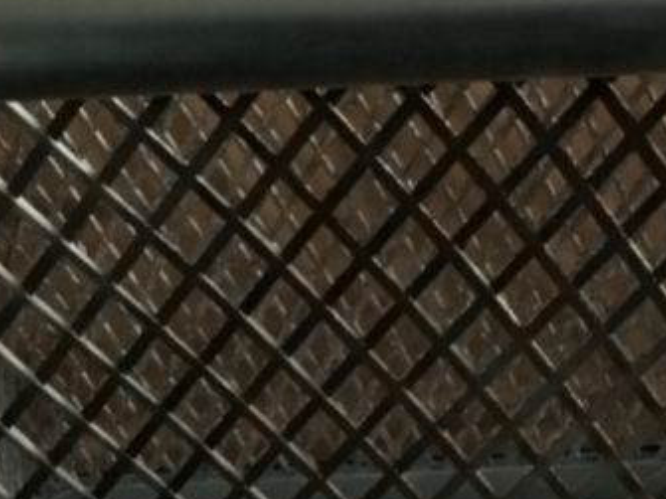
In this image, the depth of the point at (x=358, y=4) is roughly 8.3 cm.
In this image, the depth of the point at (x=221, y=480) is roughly 21.1 cm.
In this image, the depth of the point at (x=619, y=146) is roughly 9.4 cm.
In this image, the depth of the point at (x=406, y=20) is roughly 8.4 cm.
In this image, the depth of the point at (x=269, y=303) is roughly 20.2 cm.
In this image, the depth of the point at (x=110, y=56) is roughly 8.3 cm.
